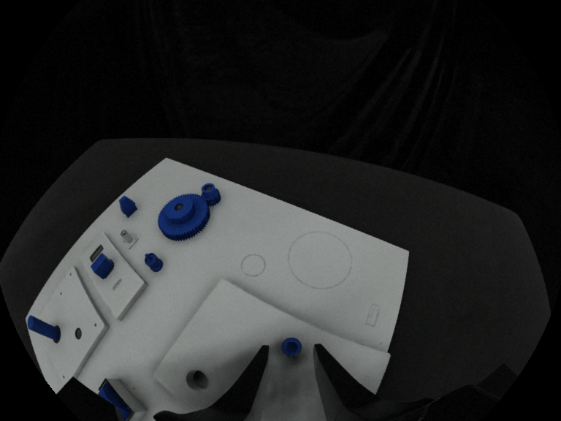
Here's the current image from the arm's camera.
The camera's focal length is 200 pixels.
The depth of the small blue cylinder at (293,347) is 11.0 centimeters.
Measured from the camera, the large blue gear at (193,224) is 19.5 centimeters away.
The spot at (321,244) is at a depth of 19.1 centimeters.
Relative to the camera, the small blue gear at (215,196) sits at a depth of 22.0 centimeters.
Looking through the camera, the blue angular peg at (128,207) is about 20.7 centimeters away.
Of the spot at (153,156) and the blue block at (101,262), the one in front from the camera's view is the blue block at (101,262).
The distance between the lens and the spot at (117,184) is 27.3 centimeters.
